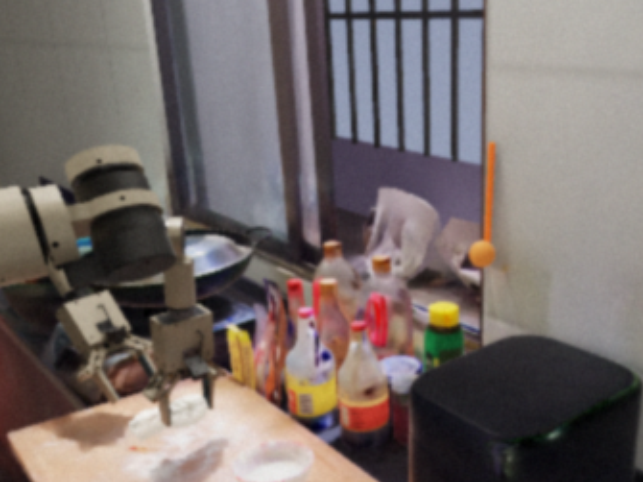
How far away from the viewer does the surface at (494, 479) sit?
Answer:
83.0 centimetres.
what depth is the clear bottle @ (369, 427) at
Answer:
122.7 centimetres.
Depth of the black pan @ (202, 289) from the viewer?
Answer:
151.8 centimetres.
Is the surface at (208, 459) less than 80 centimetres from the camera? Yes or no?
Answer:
No.
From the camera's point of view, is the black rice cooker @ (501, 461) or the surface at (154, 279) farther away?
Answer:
The surface at (154, 279).
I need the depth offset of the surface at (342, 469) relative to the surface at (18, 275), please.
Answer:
32.4 centimetres.
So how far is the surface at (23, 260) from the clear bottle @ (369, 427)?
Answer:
63.2 centimetres.
